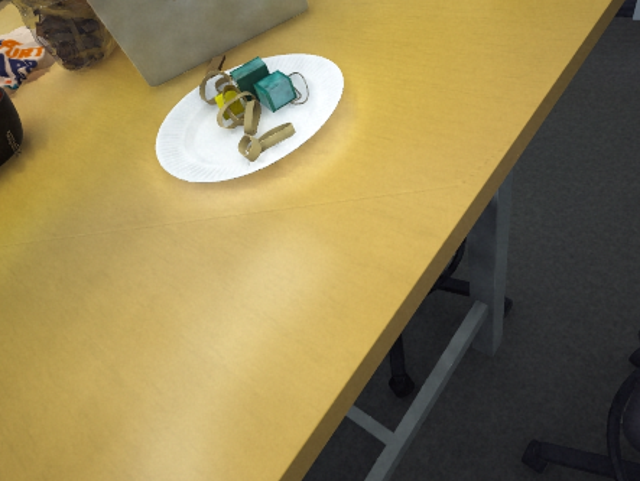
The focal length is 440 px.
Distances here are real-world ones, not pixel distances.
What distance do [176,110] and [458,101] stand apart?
32.9 cm

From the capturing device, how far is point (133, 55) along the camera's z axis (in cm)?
59.1

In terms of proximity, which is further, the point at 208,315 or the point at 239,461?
the point at 208,315

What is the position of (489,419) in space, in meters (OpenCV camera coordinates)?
(0.440, 0.469, 1.162)

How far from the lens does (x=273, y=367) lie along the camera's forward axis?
0.979ft

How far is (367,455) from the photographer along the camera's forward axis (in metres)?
1.183

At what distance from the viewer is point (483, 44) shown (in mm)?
466

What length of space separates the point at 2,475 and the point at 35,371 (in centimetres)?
8.0

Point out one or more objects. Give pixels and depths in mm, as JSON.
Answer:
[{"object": "green block", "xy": [254, 70], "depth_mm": 490}, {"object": "thick rubber band", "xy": [283, 132], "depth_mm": 436}]

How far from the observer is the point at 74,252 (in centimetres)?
44.4

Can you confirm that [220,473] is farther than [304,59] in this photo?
No

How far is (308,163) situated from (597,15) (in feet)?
1.047

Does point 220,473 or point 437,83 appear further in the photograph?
point 437,83

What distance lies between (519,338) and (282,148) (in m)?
1.103

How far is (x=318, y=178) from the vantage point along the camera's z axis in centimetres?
40.7

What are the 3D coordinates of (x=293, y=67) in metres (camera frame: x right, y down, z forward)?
(-0.032, -0.210, 0.528)

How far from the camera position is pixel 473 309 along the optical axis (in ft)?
3.473

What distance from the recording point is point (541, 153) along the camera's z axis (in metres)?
1.682
